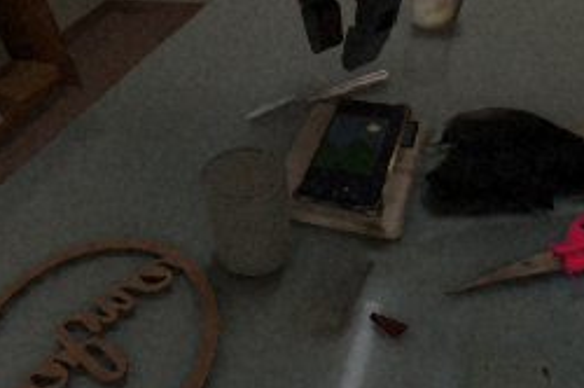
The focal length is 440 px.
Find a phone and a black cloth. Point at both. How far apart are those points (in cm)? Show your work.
Phone: at (353, 136), depth ≈ 43.7 cm
Black cloth: at (482, 164), depth ≈ 38.9 cm
Gap across the image ≈ 10.8 cm
Depth gap = 43.7 − 38.9 = 4.8 cm
Straight-line distance = √(gap across the image² + depth gap²) = √(10.8² + 4.8²) = 11.8 cm
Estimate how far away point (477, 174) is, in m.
0.383
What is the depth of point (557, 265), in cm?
33.4
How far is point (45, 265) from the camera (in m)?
0.390
